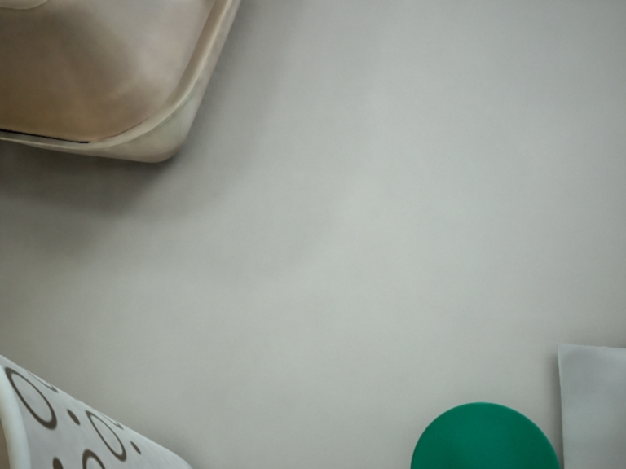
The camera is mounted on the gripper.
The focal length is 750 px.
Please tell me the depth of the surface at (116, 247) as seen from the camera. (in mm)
255mm
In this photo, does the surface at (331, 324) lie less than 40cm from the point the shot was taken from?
Yes
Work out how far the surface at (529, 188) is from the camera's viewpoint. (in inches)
8.9in
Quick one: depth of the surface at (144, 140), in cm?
22.5cm
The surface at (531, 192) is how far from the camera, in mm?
226mm
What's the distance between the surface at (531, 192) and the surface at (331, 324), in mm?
72mm
